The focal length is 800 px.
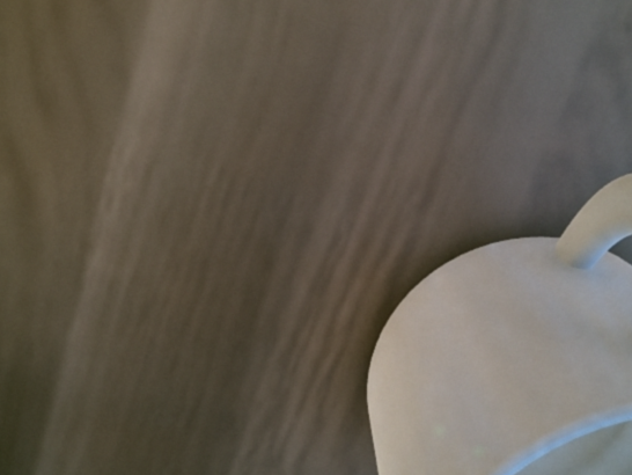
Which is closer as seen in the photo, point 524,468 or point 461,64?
point 461,64

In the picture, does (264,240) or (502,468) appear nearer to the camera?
(502,468)

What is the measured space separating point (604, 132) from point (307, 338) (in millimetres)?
87

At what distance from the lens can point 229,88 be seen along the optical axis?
184 millimetres

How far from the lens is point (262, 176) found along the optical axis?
19.0cm

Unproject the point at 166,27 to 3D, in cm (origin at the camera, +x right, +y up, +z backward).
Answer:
(-3.3, 4.7, -17.9)

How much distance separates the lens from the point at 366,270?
199 millimetres

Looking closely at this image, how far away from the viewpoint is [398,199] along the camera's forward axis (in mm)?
193

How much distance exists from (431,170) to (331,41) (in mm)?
38

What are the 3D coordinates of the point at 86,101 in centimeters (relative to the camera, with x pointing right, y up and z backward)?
(-5.3, 3.1, -18.4)

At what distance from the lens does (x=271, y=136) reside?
0.19m

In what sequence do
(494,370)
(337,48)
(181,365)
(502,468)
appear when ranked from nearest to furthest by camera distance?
(502,468) < (494,370) < (337,48) < (181,365)

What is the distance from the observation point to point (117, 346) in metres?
0.20

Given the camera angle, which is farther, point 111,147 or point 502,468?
point 111,147

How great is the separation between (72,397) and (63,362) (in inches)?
0.41

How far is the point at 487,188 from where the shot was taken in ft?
0.63

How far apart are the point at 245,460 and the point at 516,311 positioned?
0.10m

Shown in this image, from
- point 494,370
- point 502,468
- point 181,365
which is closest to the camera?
point 502,468

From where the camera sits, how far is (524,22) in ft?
0.60

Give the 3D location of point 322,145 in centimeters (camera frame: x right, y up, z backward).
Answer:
(0.1, 2.2, -18.9)

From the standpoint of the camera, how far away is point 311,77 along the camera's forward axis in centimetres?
18.4

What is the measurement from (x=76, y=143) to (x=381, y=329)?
8.7 centimetres
